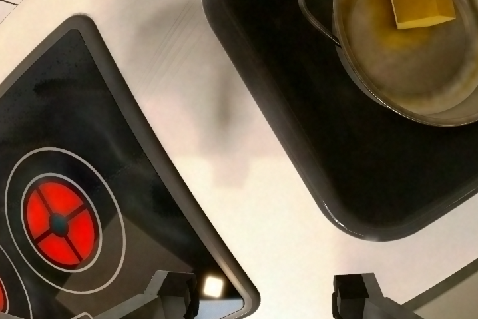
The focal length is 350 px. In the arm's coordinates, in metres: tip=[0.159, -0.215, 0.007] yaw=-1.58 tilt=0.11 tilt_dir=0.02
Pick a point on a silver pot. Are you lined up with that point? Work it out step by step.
Silver pot: at (443, 54)
Where the gripper would land: (270, 236)
Gap right in the picture ≈ 0.117 m
Gap up in the picture ≈ 0.103 m
Picture right, in the arm's axes = (cos(yaw), sin(yaw)) = (cos(-1.58), sin(-1.58)) = (-0.009, -1.000)
Picture up, in the arm's axes = (-sin(yaw), cos(yaw)) = (1.000, -0.009)
Move = gap right × picture right + gap up × picture up = 0.117 × (-0.009, -1.000) + 0.103 × (1.000, -0.009) = (0.102, -0.118) m
New position = tip + move = (0.159, -0.215) + (0.102, -0.118) = (0.261, -0.333) m
Length of the move = √(0.102² + (-0.118)²) = 0.156 m
Lined up (within 0.02 m)? 0.156 ≥ 0.02, so no
